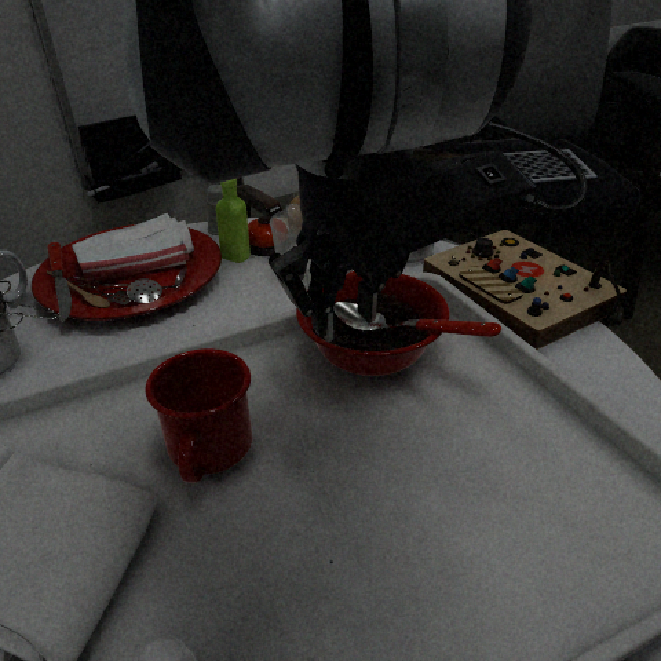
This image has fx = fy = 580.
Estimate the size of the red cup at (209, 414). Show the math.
Real size: about 11.4 cm
Edge pixels: (185, 351), (230, 468)
Size in the image = sqrt((230 - 185)^2 + (468 - 351)^2) = 125 px
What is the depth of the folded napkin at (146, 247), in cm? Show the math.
Real size: about 16.2 cm
Edge pixels: (81, 268), (189, 234)
Size in the image = sqrt((189 - 81)^2 + (268 - 234)^2) = 113 px
Depth = focal length * real size / size in the image = 580 * 16.2 / 113 = 83.2 cm
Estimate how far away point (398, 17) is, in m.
0.230
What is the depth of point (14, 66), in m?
1.307
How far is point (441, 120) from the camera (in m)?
0.258
